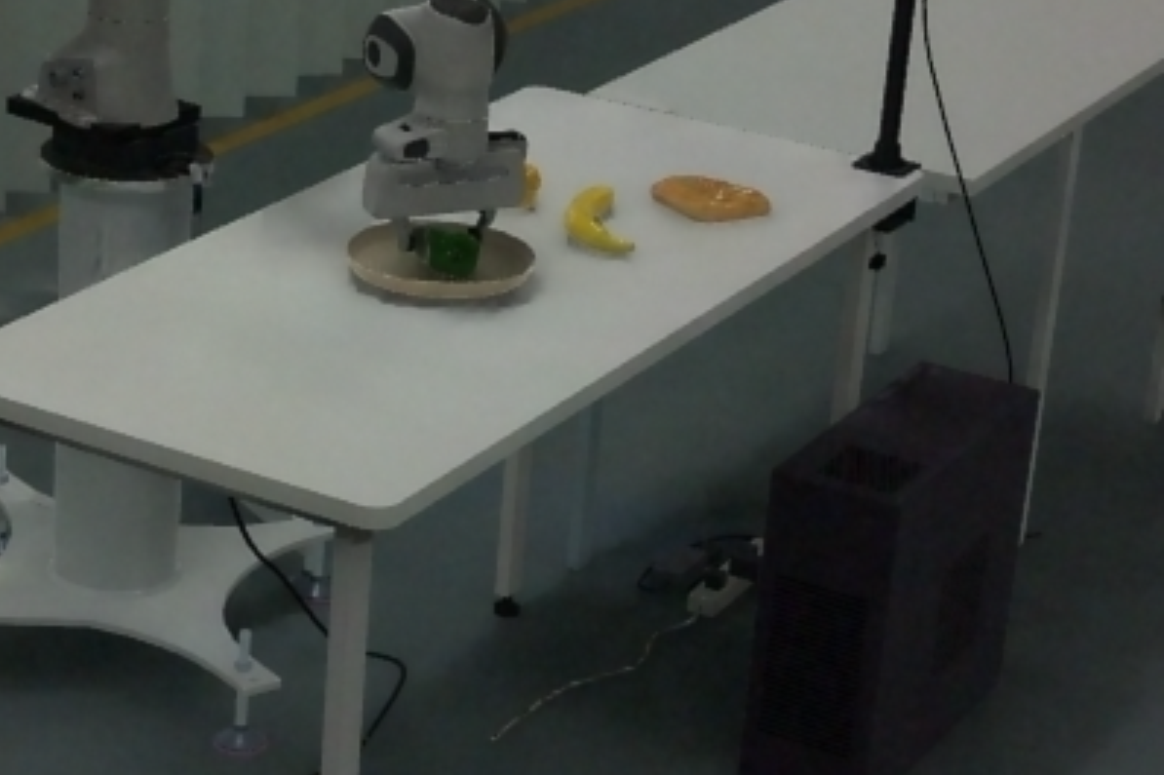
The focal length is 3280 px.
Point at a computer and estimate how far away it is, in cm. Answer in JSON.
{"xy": [931, 527], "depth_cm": 426.4}
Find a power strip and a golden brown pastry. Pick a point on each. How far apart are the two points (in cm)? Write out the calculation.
Power strip: at (741, 562), depth ≈ 494.2 cm
Golden brown pastry: at (677, 194), depth ≈ 413.6 cm
Gap across the image ≈ 55.0 cm
Depth gap = 494.2 - 413.6 = 80.6 cm
Straight-line distance = √(gap across the image² + depth gap²) = √(55.0² + 80.6²) = 97.6 cm
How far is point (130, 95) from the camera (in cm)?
436.4
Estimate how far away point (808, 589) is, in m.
4.25
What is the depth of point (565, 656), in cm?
474.9
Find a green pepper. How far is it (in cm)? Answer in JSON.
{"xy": [451, 252], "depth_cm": 382.9}
